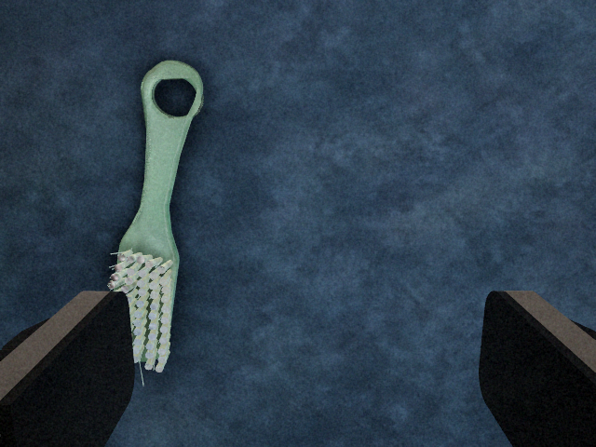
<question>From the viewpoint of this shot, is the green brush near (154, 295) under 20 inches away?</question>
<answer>yes</answer>
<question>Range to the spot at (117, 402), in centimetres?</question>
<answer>8.6 centimetres</answer>
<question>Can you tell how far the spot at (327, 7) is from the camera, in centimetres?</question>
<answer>23.6 centimetres</answer>
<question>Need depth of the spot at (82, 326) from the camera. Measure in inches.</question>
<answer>2.9 inches</answer>
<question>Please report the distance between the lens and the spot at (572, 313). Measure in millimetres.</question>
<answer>272 millimetres</answer>
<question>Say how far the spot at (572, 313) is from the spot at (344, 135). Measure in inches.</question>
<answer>6.3 inches</answer>
